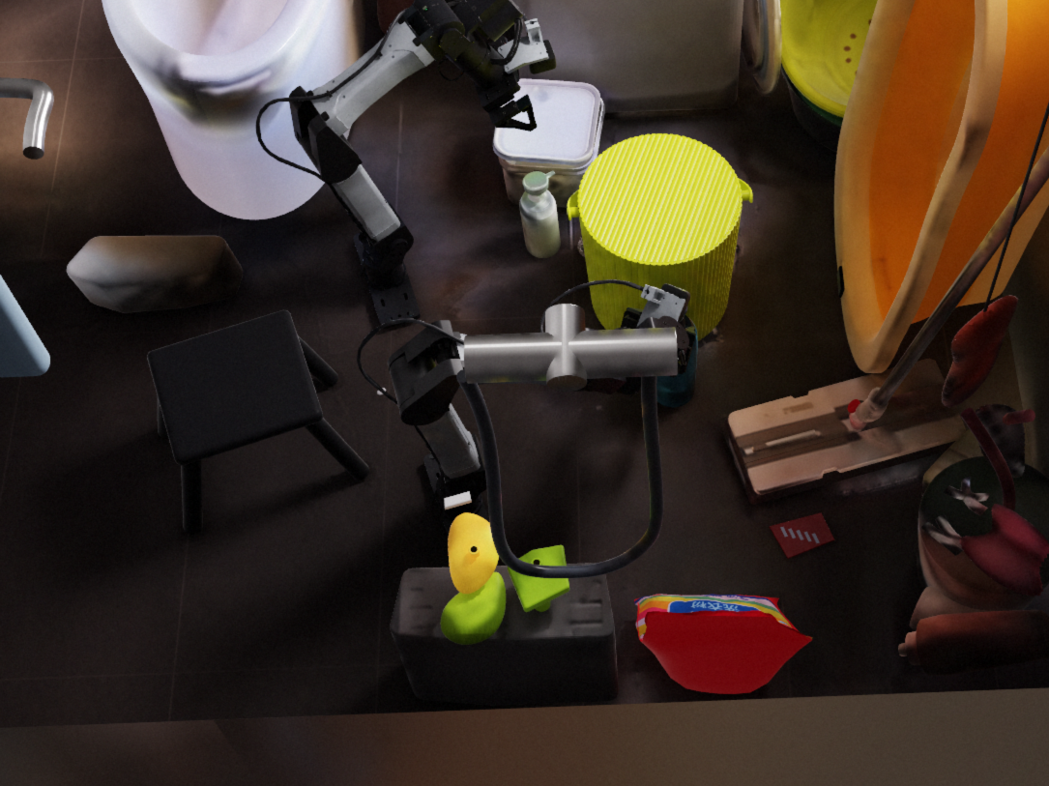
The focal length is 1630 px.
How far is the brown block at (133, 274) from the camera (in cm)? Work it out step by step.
Real span: about 28.2 cm
Edges: (67, 274), (242, 274)
Span in pixels = 242 - 67 = 175 px
Distance = focal length * real span / span in pixels = 1630 * 28.2 / 175 = 262.7 cm
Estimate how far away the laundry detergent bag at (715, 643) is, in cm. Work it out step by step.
Real span: about 22.5 cm
Edges: (643, 643), (806, 643)
Span in pixels = 806 - 643 = 163 px
Distance = focal length * real span / span in pixels = 1630 * 22.5 / 163 = 225.0 cm
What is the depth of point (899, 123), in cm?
264.6
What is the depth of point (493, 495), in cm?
186.0
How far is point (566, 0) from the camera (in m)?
2.696
